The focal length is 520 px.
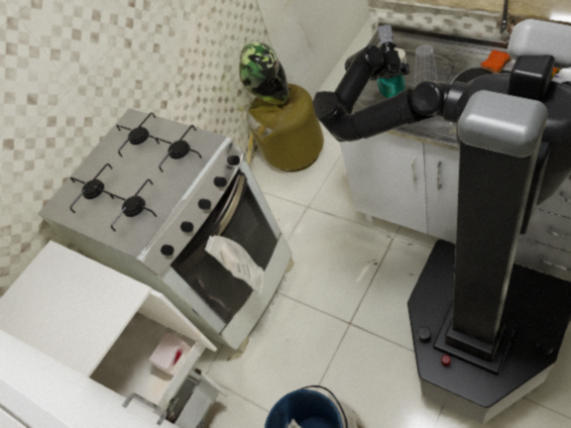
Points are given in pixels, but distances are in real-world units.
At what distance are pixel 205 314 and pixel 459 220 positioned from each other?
1155 mm

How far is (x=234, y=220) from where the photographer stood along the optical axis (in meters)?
2.041

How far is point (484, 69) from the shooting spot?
6.571ft

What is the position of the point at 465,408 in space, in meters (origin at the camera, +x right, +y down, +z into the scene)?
(0.688, 0.745, 1.962)

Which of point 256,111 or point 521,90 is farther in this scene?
point 256,111

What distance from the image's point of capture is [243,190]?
1.998 meters

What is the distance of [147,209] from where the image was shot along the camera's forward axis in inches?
70.39

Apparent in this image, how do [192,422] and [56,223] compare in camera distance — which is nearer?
[56,223]

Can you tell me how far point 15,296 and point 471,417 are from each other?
5.648ft

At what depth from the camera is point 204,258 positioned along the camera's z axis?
76.61 inches

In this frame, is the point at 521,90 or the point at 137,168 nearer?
the point at 521,90

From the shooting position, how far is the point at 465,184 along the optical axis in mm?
1180

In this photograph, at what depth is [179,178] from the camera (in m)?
1.879

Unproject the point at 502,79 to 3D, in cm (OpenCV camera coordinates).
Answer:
(52.6, -32.6, 124.1)

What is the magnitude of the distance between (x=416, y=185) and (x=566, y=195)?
1.929 feet

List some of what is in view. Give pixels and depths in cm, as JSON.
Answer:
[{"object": "oven door", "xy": [193, 274], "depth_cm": 192.8}, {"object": "helmet", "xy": [264, 77], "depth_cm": 259.0}, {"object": "drawer", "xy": [555, 262], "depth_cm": 207.9}, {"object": "towel", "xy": [238, 256], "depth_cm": 196.3}]

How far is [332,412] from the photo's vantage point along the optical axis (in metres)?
2.059

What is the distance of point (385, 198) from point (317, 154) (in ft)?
2.302
